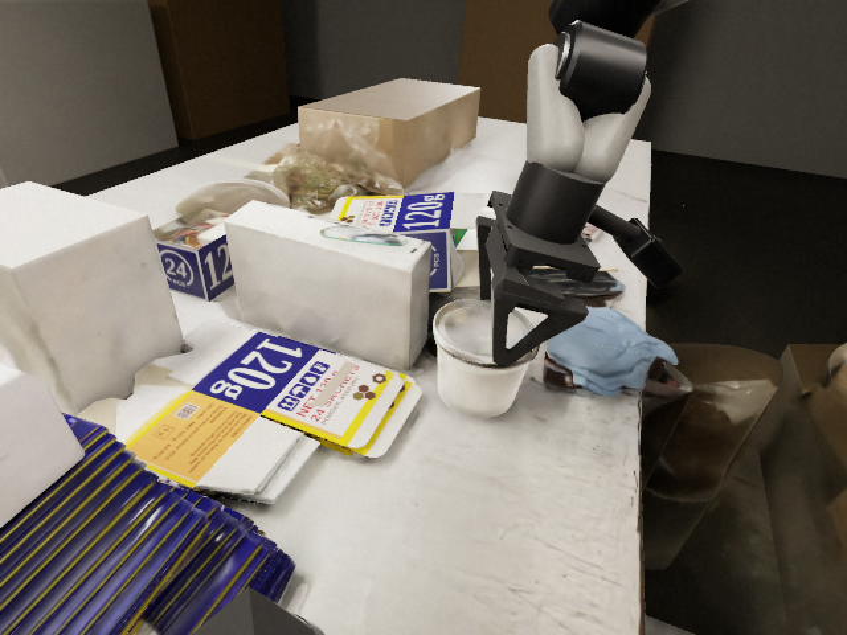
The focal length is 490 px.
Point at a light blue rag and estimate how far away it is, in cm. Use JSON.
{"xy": [616, 344], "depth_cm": 52.7}
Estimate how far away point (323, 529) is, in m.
0.347
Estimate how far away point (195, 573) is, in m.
0.267
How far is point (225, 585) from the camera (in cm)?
27.0
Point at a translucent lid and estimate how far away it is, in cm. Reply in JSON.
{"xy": [471, 340], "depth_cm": 40.4}
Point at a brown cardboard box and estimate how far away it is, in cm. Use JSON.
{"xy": [400, 143], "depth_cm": 85.1}
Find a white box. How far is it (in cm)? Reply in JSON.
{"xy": [375, 291], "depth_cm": 44.9}
